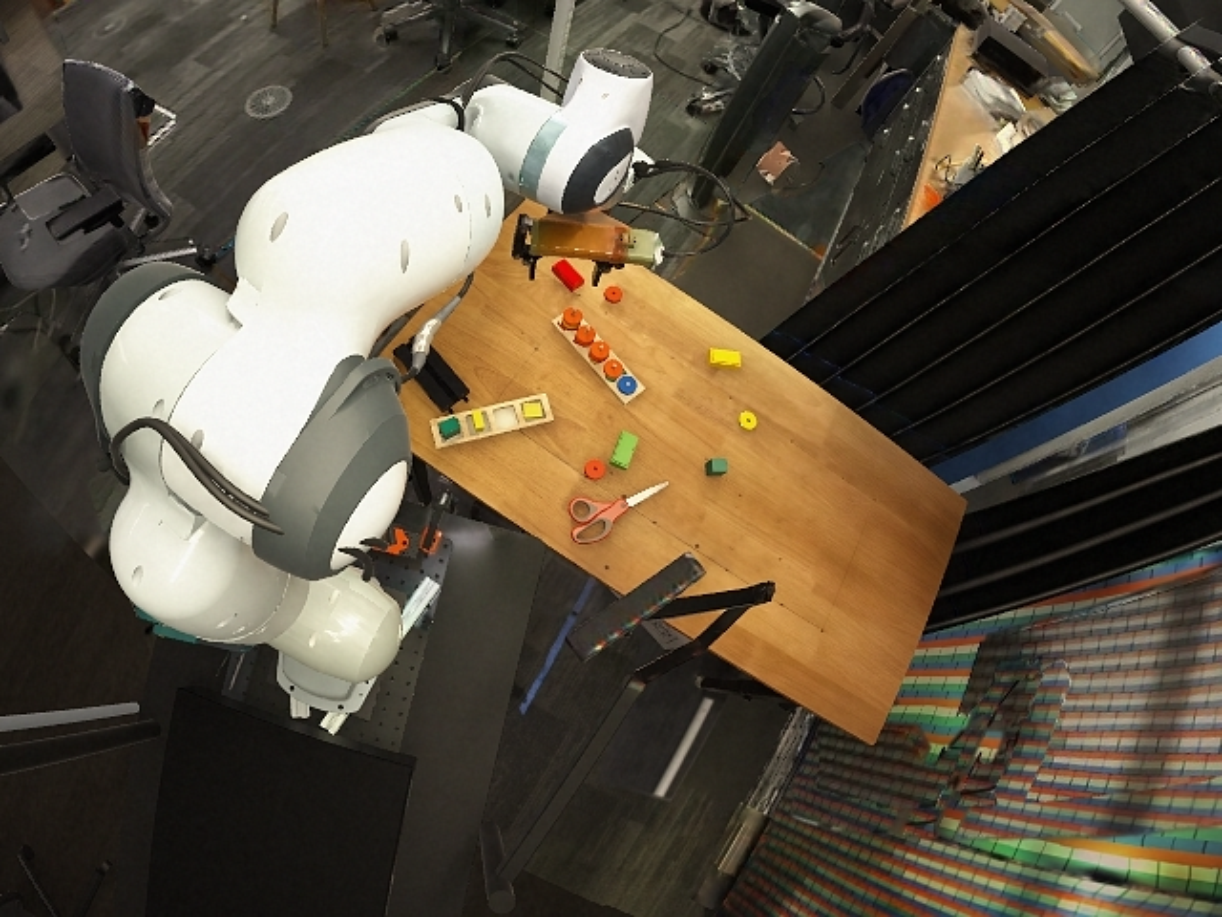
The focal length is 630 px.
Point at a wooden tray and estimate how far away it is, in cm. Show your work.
Pixel: (512, 411)
Edge pixels: (433, 435), (549, 407)
Apparent size = sqrt((549 - 433)^2 + (435 - 407)^2) = 119 px
Real size ≈ 21.2 cm
Distance = focal length * real size / apparent size = 630 * 21.2 / 119 = 112.2 cm
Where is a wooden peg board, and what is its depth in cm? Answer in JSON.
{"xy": [611, 356], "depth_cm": 118.8}
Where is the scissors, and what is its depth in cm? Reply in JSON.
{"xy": [606, 509], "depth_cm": 110.1}
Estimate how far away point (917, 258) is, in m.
1.07
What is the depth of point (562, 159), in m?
0.51
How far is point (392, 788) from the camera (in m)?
0.78
